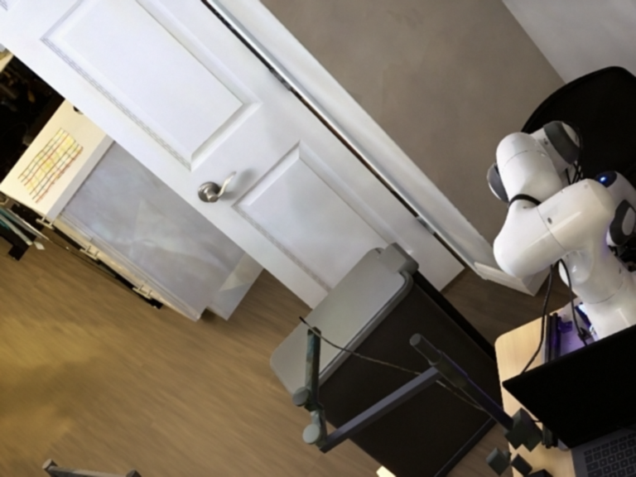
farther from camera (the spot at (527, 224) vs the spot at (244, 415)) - The spot at (244, 415)
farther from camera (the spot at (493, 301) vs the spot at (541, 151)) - The spot at (493, 301)
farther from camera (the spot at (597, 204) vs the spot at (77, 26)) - The spot at (77, 26)
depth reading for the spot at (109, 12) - 10.5 ft
